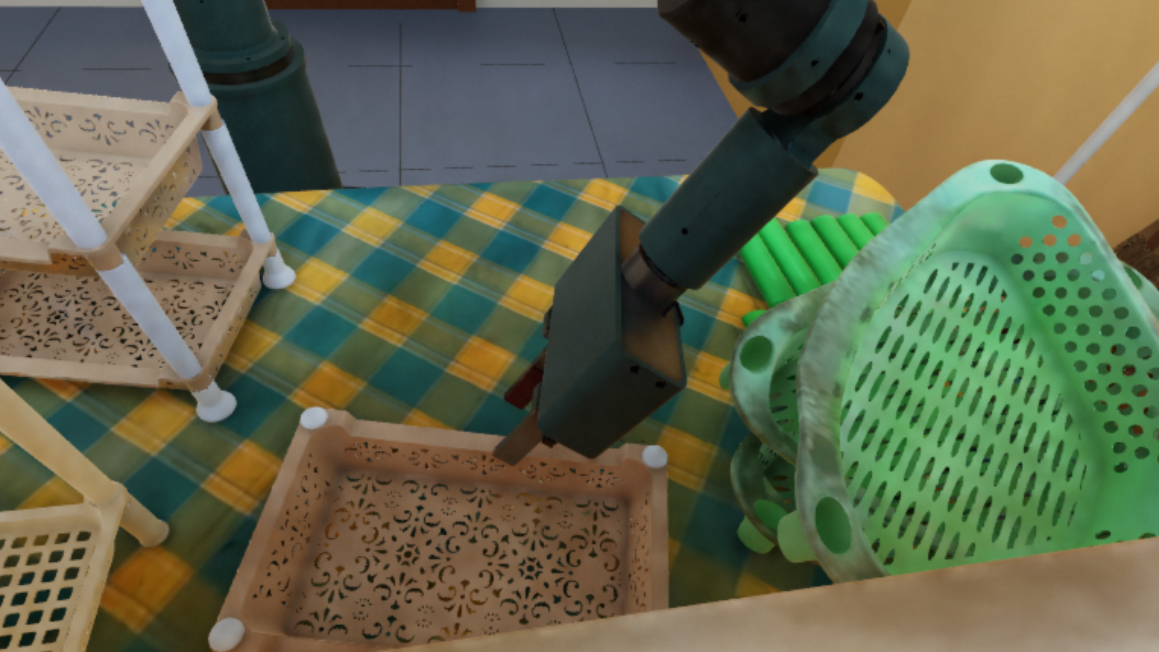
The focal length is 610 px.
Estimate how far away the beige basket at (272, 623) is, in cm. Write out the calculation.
Actual size ≈ 27.2 cm
Opposite edges: (253, 531), (668, 577)
Size in pixels = √((668 − 253)² + (577 − 531)²) = 418 px
Depth = focal length × actual size ÷ size in pixels = 610 × 27.2 ÷ 418 = 39.7 cm
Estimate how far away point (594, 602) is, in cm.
43.1
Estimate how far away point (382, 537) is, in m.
0.449
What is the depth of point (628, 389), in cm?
30.3
